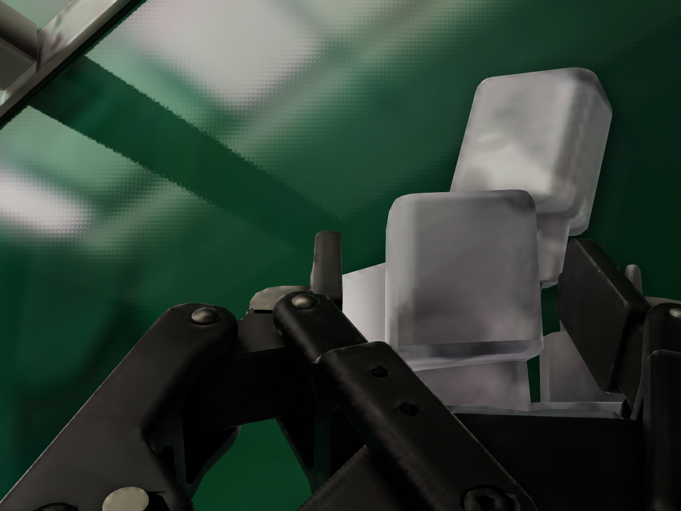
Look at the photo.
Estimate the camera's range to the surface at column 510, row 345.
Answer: 159 millimetres.
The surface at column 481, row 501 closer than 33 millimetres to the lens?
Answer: No.
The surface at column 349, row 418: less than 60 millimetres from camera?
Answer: No.
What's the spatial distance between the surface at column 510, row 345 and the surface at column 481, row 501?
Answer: 88 millimetres.
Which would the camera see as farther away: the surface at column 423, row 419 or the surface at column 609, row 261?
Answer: The surface at column 609, row 261.
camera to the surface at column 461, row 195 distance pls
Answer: 170 millimetres.
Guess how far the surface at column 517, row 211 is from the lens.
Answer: 168 millimetres.
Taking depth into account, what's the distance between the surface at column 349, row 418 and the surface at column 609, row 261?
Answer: 86 millimetres.
